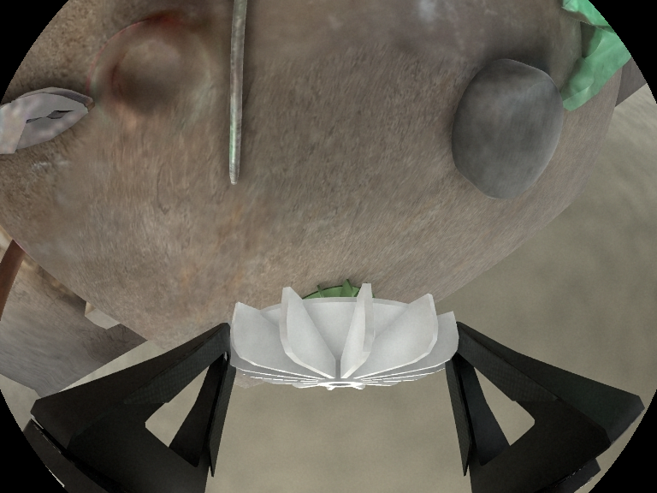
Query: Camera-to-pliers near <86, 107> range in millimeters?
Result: 55
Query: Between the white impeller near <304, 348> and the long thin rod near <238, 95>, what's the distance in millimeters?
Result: 102
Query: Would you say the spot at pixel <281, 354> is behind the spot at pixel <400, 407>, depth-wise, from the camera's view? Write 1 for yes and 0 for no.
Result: 0
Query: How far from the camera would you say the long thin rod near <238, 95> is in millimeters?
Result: 87
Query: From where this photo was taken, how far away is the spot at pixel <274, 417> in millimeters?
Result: 1113
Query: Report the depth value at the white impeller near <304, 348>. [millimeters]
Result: 71
